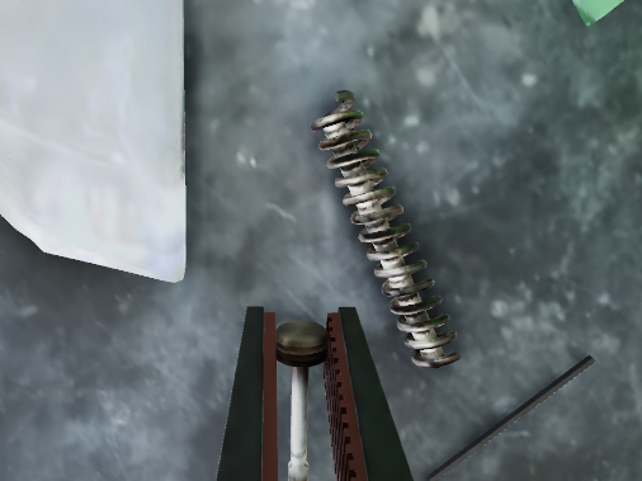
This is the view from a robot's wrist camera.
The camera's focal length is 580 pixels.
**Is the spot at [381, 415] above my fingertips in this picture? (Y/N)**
N.

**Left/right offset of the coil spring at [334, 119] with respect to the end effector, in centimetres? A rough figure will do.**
About 1 cm right, I think.

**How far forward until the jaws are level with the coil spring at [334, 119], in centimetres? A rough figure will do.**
Still 6 cm.

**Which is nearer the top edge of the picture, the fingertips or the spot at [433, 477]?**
The fingertips are closer to the top edge than the spot at [433, 477].

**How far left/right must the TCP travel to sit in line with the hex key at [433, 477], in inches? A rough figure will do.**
Best guess: 2 in right.

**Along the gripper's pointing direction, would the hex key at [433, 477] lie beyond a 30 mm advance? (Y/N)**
N.

